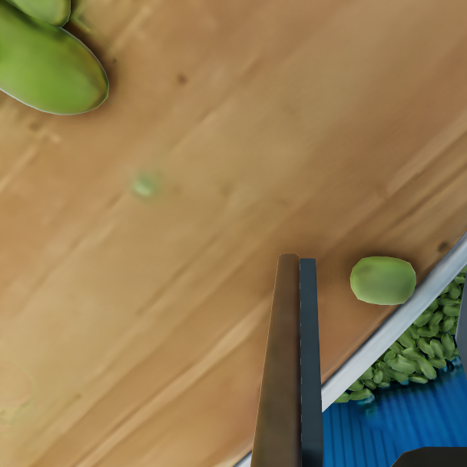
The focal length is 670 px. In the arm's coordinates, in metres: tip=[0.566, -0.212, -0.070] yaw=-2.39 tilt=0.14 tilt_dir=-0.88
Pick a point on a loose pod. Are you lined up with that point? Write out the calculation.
Loose pod: at (39, 65)
Where the gripper would land: (384, 288)
Gap right in the picture: about -0.062 m
Gap up in the picture: about 0.047 m
Picture right, in the arm's axes = (cos(yaw), sin(yaw)) = (cos(-2.39), sin(-2.39)) = (-0.731, -0.683)
Picture up, in the arm's axes = (-sin(yaw), cos(yaw)) = (0.683, -0.731)
Move = gap right * picture right + gap up * picture up = -0.062 * (-0.731, -0.683) + 0.047 * (0.683, -0.731) = (0.077, 0.008) m
Goal = tip + move = (0.566, -0.212) + (0.077, 0.008) = (0.643, -0.204) m
Length of the move = sqrt(0.077^2 + 0.008^2) = 0.077 m
Lined up (within 0.02 m)? 0.077 >= 0.02, so no
